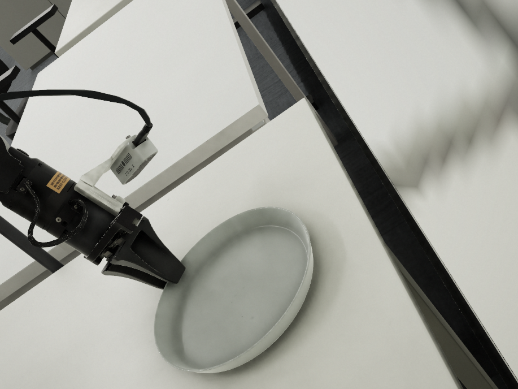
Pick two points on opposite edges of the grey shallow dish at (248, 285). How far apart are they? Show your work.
Actual span ≈ 18.4 cm
Edge pixels: (166, 361), (304, 223)
Apparent span = sqrt((304 - 166)^2 + (361 - 223)^2) = 195 px
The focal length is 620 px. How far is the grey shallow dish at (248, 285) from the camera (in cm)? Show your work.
Depth = focal length * actual span / apparent span = 620 * 18.4 / 195 = 58.5 cm
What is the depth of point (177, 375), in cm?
58.0
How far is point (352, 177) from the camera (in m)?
1.854
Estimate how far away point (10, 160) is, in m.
0.590
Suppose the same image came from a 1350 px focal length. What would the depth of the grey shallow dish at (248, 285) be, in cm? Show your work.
Depth = focal length * actual span / apparent span = 1350 * 18.4 / 195 = 127.4 cm
